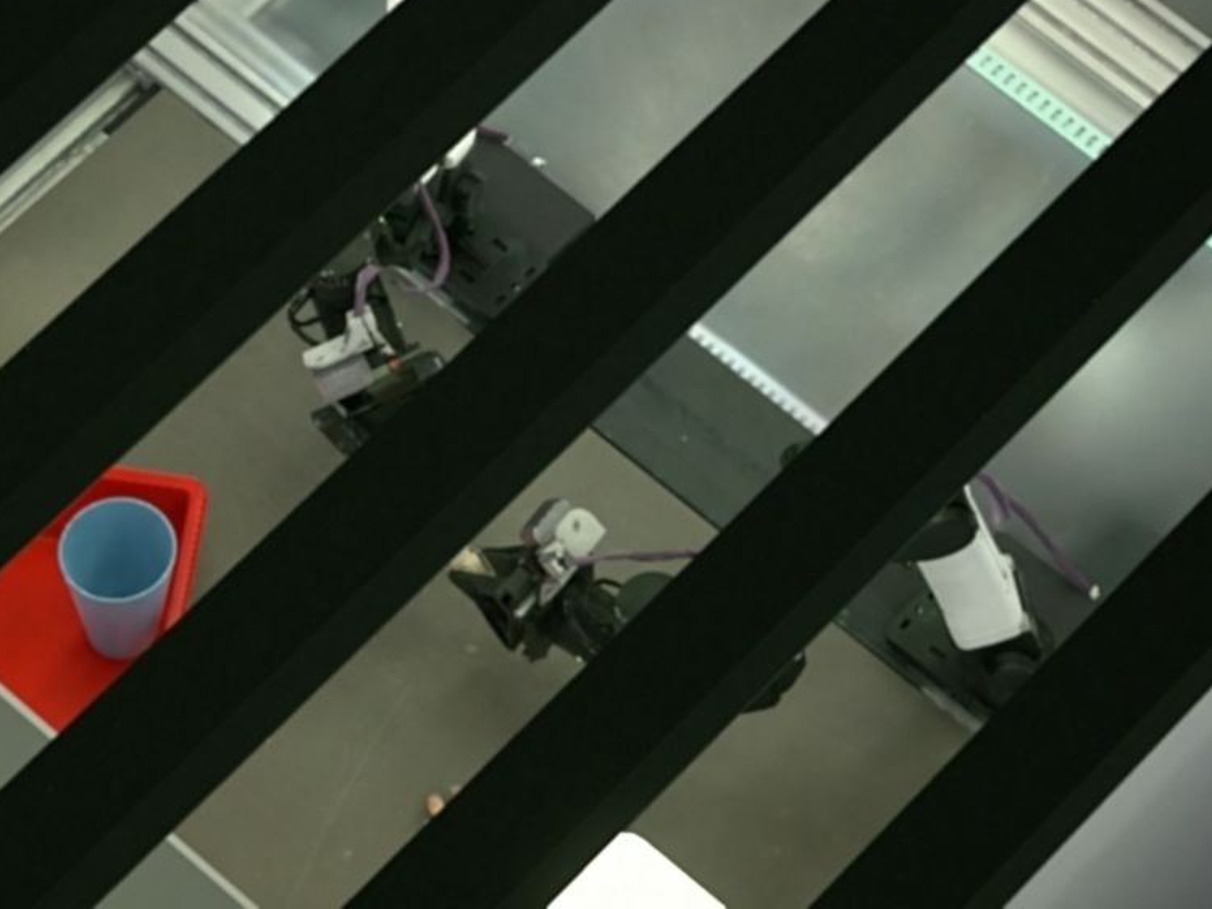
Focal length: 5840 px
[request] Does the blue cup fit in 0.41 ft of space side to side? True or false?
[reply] True
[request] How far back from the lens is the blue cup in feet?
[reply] 14.9 ft
